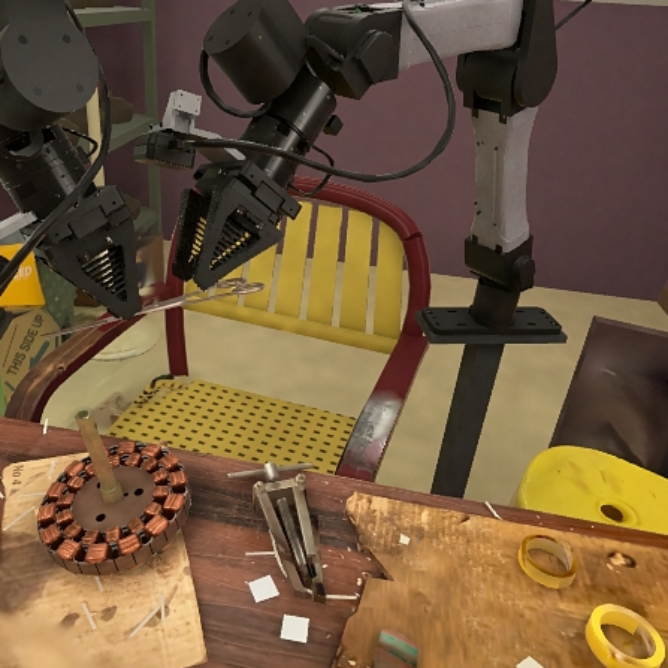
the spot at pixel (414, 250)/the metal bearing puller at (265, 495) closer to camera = metal bearing puller at (265, 495)
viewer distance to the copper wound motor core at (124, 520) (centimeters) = 50
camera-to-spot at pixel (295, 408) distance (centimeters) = 117
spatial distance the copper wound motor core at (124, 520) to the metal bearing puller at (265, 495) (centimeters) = 13
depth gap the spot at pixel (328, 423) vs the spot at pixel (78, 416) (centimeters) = 68
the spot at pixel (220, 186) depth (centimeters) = 47
